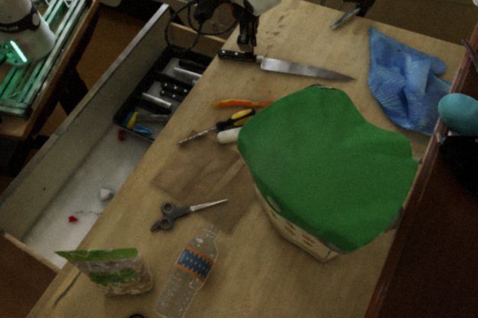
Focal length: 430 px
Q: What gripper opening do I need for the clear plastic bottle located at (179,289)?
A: About 64 mm across.
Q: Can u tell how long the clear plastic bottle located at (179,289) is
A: I'd guess 190 mm.
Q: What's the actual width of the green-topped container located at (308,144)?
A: About 256 mm, judging by the image.
